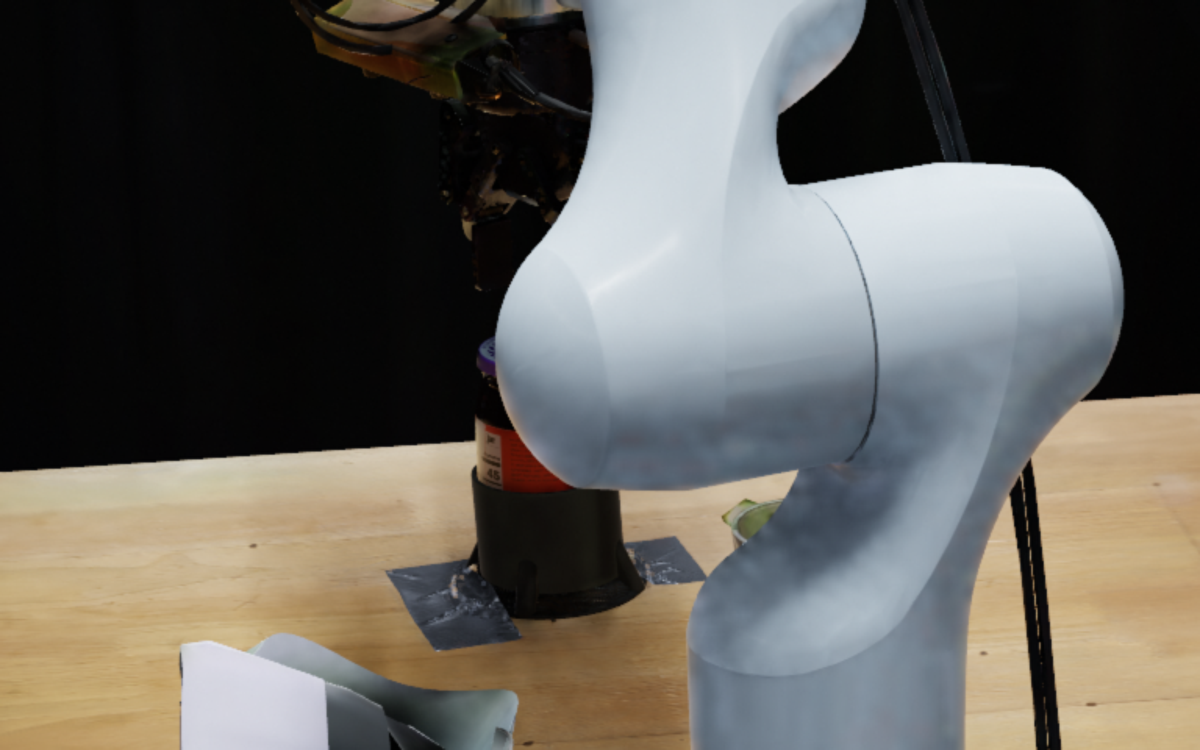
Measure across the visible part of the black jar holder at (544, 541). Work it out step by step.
Actual size ≈ 8.2 cm
Edges: (476, 541), (628, 551)
Size in the image = sqrt((628 - 476)^2 + (551 - 541)^2) = 152 px
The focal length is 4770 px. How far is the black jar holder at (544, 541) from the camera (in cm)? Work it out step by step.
Depth = focal length * actual size / size in the image = 4770 * 8.2 / 152 = 257.3 cm
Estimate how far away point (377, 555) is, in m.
2.662
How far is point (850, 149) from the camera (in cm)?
306.6
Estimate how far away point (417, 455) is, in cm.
281.2
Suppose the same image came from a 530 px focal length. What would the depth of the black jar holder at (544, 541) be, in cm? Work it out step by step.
Depth = focal length * actual size / size in the image = 530 * 8.2 / 152 = 28.6 cm
